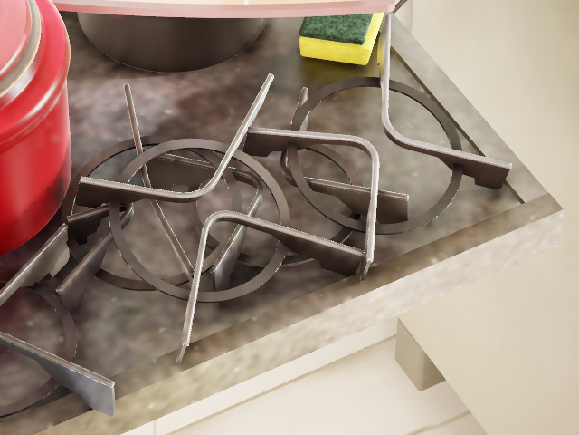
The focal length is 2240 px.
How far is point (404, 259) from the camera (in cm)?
175.4
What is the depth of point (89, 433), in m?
1.670
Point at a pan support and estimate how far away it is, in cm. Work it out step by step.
Position in the image: (459, 159)
Edges: (321, 88), (430, 221)
Span in pixels = sqrt((430 - 321)**2 + (221 - 88)**2) = 172 px
Real span ~ 14.2 cm
Distance = focal length * real span / span in pixels = 2240 * 14.2 / 172 = 184.9 cm
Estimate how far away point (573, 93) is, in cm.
216.4
